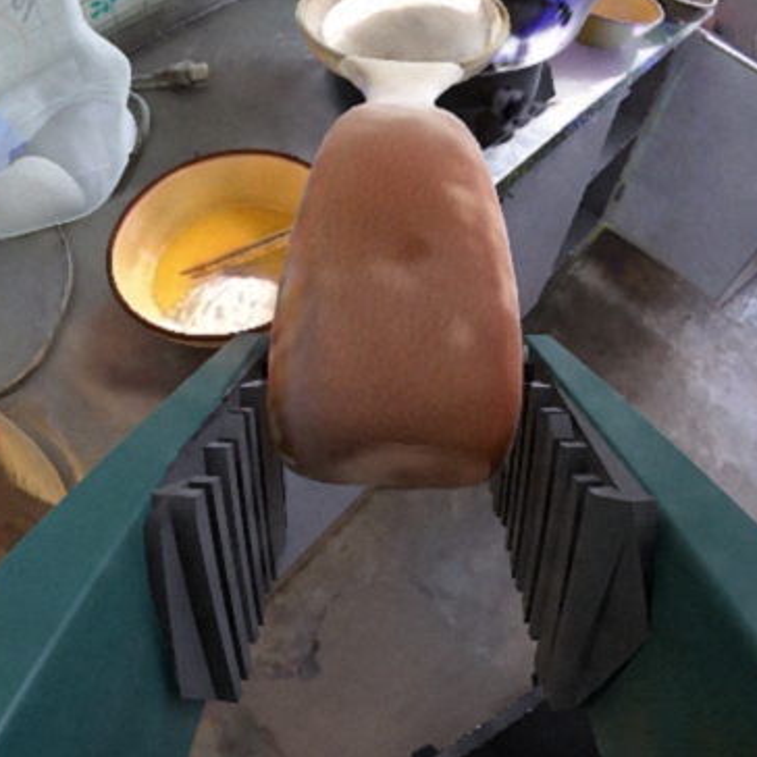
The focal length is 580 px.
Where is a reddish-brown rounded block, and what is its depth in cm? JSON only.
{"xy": [373, 362], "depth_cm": 5.8}
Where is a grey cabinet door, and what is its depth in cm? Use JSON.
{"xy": [701, 211], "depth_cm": 116.6}
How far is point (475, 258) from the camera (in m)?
0.068
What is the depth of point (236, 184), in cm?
46.9
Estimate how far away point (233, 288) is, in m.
0.423
